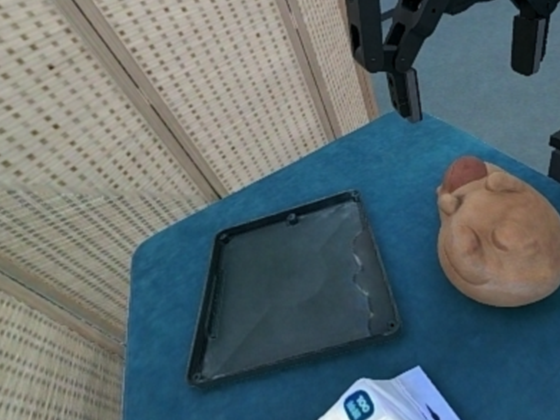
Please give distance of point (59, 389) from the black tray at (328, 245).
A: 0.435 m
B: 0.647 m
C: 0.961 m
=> B
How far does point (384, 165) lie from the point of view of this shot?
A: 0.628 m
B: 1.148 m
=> A
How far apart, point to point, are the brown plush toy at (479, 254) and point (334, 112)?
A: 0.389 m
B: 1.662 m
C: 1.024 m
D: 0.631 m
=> C
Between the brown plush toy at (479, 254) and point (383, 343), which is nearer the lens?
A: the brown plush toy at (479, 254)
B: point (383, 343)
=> A
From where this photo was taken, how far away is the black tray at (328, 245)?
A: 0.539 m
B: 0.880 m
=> A
